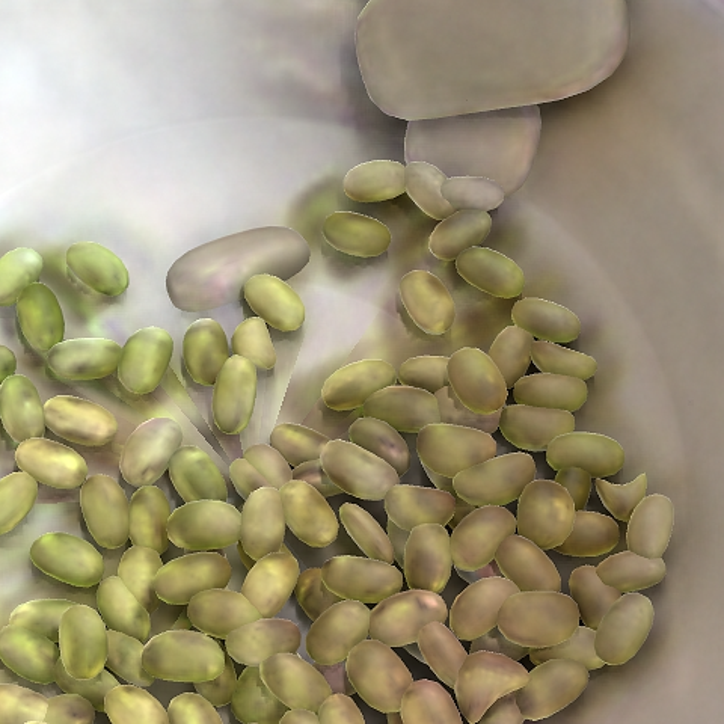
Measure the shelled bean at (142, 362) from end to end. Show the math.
Physical span ~ 1.1 cm
Edges: (133, 392), (154, 327)
Span in pixels = sqrt((154 - 133)**2 + (392 - 327)**2) = 68 px
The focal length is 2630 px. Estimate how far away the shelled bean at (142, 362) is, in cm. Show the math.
Depth = focal length * physical span / span in pixels = 2630 * 1.1 / 68 = 42.5 cm
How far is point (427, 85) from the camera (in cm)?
42.5
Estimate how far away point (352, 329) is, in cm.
42.5
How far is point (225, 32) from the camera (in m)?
0.44
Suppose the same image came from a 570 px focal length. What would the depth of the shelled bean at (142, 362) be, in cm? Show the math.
Depth = focal length * physical span / span in pixels = 570 * 1.1 / 68 = 9.2 cm
